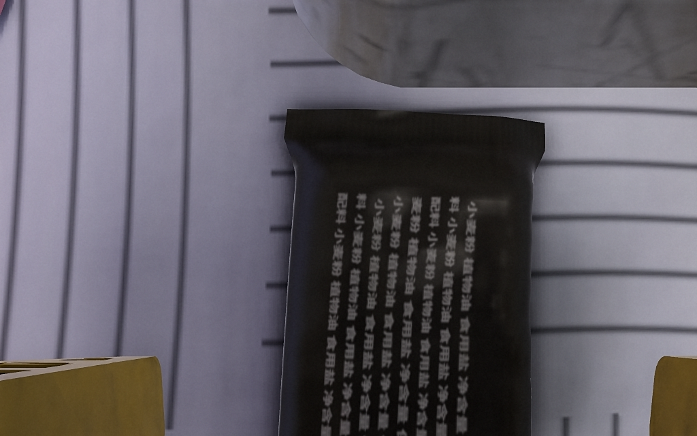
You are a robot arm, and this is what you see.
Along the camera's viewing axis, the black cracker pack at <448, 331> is 17 cm out.
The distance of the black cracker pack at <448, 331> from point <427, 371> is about 1 cm.
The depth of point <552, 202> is 19 cm.
